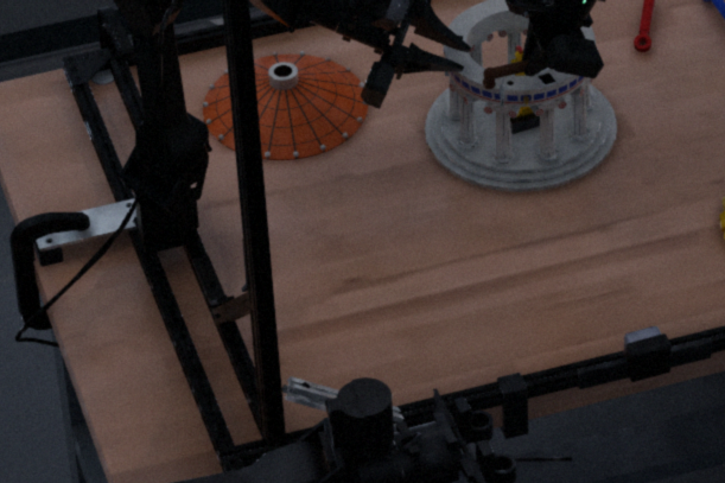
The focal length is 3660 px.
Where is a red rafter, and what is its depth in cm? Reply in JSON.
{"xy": [646, 18], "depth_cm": 463.5}
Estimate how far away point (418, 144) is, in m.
4.498
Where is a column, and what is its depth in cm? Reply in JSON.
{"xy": [545, 148], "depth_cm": 442.7}
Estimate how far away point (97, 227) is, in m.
4.362
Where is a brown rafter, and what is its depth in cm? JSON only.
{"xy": [496, 70], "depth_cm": 432.3}
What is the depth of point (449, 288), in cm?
429.9
